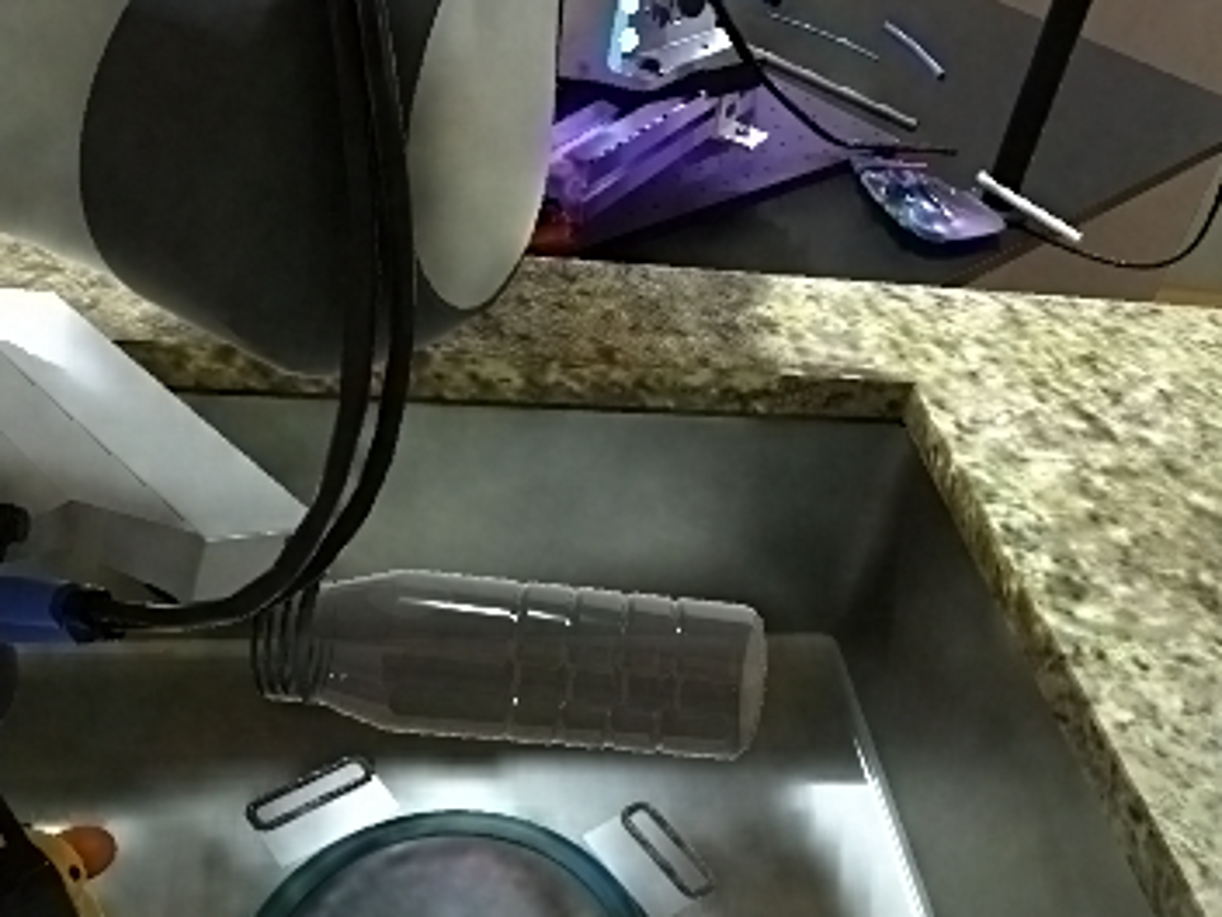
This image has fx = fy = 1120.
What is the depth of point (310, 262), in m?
0.20
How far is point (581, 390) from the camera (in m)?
0.44
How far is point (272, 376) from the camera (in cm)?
41.4
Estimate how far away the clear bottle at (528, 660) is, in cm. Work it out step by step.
Real size ≈ 20.4 cm
Endpoints: (250, 637), (763, 680)
Size in the image = sqrt((763 - 250)^2 + (680 - 637)^2) = 515 px
Depth = focal length * real size / size in the image = 1120 * 20.4 / 515 = 44.4 cm
